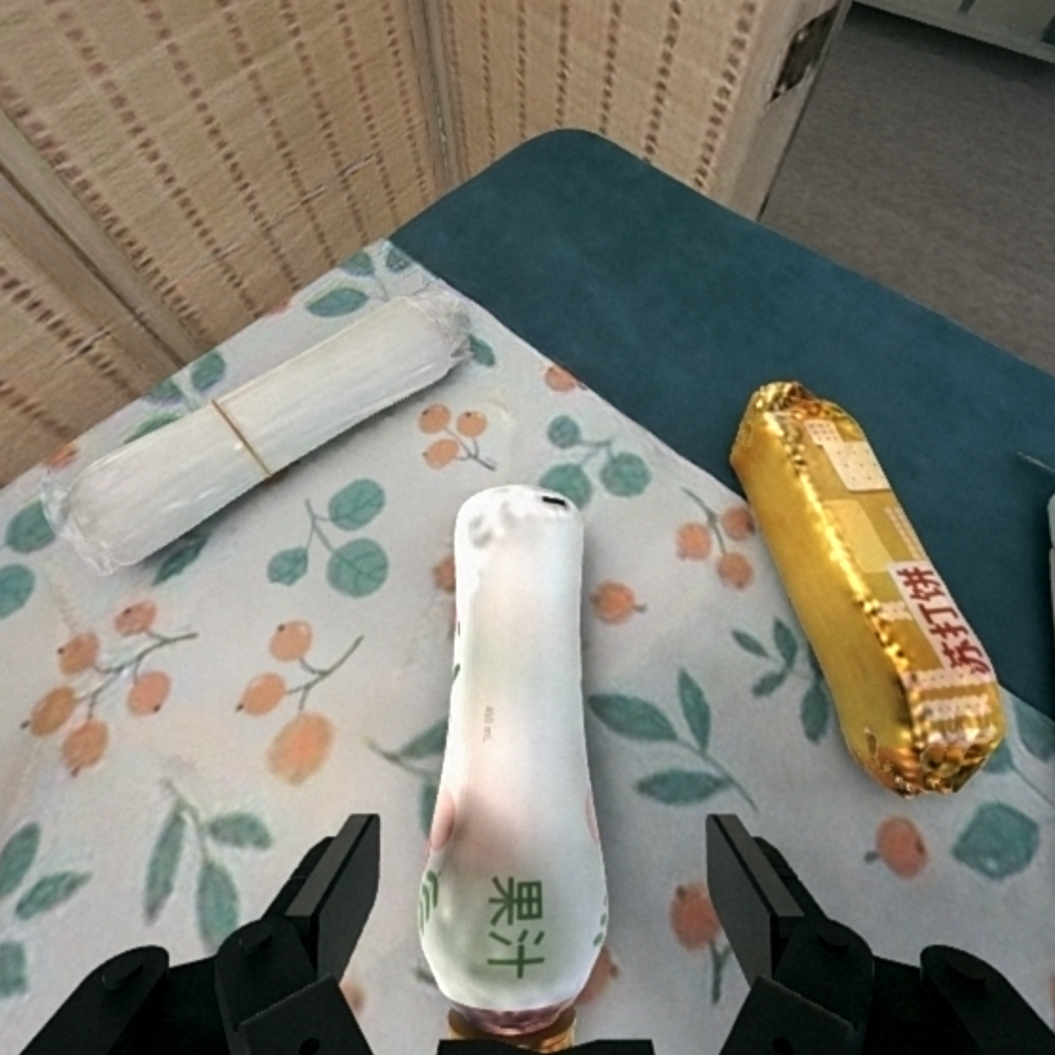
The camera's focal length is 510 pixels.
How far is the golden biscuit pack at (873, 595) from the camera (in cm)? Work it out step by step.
Actual size: about 20.0 cm
Endpoints: (786, 382), (955, 792)
Size in the image = sqrt((955 - 786)^2 + (792 - 382)^2) = 443 px
Distance from the camera = focal length * actual size / size in the image = 510 * 20.0 / 443 = 23.0 cm
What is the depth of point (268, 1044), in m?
0.067
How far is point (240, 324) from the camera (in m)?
0.599
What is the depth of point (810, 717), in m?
0.255
